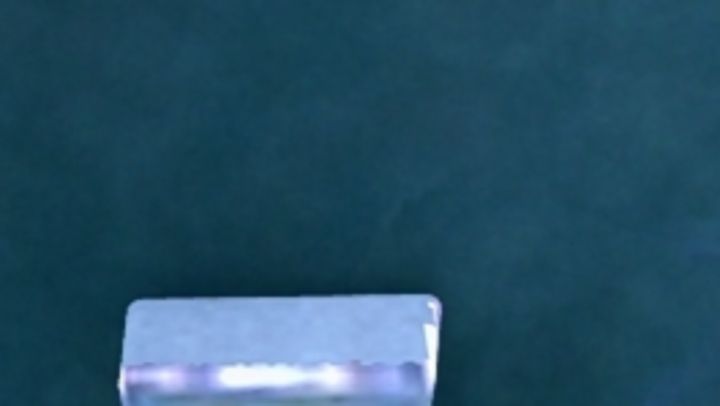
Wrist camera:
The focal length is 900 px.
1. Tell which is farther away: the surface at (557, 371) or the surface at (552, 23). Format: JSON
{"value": "surface at (557, 371)"}
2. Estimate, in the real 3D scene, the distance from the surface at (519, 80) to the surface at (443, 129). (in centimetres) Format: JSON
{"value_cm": 1.4}
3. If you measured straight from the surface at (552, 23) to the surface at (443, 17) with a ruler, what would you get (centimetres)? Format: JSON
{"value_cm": 1.6}
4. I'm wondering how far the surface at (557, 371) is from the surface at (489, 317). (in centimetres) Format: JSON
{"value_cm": 1.9}
